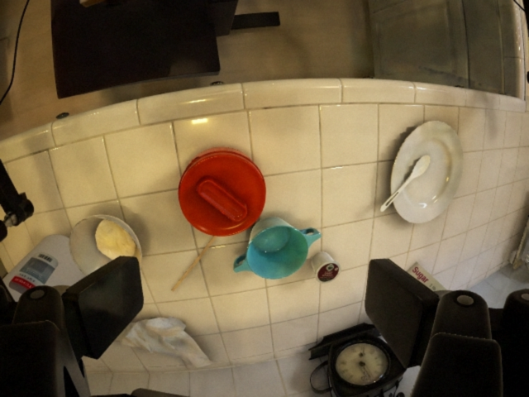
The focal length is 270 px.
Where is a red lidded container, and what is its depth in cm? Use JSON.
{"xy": [233, 190], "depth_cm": 35.8}
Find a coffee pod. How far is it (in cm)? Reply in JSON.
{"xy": [319, 263], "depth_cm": 45.9}
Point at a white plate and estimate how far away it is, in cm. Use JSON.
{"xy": [438, 174], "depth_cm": 47.7}
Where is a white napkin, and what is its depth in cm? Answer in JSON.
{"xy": [187, 348], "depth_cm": 50.2}
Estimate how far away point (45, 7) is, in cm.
81.6
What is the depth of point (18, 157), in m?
0.320
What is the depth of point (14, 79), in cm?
91.3
